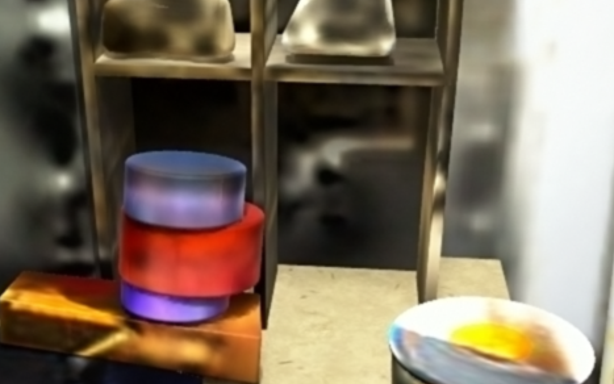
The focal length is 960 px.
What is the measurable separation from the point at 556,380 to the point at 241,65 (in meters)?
0.325

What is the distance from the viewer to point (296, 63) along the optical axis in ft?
2.203

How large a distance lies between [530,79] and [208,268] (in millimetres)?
377

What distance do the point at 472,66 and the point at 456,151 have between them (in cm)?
8.1

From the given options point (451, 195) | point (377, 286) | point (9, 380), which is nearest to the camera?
point (9, 380)

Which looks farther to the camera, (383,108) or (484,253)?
(484,253)

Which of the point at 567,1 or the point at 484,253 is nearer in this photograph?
the point at 567,1

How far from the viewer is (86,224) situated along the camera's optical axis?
0.708 m

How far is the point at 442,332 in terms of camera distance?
481 mm

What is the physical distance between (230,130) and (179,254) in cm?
19.3

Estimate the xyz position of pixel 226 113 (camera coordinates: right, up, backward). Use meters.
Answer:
(-0.066, 0.064, -0.789)

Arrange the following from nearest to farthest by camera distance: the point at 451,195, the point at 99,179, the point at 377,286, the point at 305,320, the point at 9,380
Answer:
the point at 9,380, the point at 99,179, the point at 305,320, the point at 377,286, the point at 451,195

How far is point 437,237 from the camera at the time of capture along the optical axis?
700mm

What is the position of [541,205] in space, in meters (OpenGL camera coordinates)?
(0.219, -0.013, -0.901)

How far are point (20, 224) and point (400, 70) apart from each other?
0.299 meters

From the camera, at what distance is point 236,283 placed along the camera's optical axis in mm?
645

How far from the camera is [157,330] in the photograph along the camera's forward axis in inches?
25.75

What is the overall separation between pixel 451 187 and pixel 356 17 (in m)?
0.297

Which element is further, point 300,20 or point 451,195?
point 451,195

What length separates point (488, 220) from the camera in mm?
910

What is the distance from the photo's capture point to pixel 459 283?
2.678 feet

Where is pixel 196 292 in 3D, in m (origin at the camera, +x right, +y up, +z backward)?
(-0.072, -0.066, -0.632)

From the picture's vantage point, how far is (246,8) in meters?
0.755
